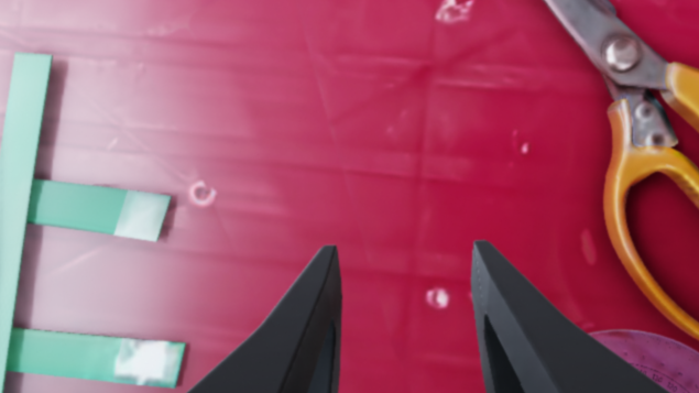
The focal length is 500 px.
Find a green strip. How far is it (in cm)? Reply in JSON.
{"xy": [149, 360], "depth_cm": 19.9}
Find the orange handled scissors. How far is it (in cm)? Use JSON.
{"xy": [635, 122], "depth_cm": 19.2}
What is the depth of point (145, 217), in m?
0.20
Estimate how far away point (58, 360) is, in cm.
20.1
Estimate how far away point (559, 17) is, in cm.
19.8
